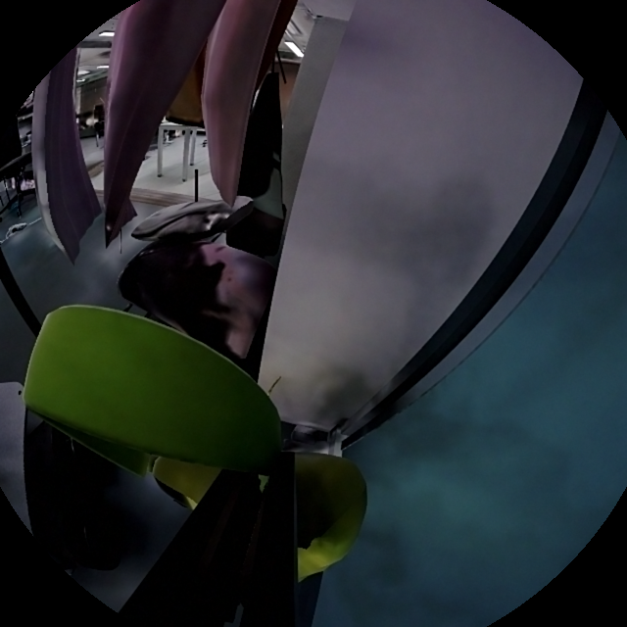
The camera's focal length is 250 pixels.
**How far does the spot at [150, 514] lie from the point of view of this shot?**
about 41.4 centimeters

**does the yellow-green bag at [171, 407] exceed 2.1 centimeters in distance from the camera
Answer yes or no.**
yes

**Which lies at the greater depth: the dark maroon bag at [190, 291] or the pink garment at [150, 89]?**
the dark maroon bag

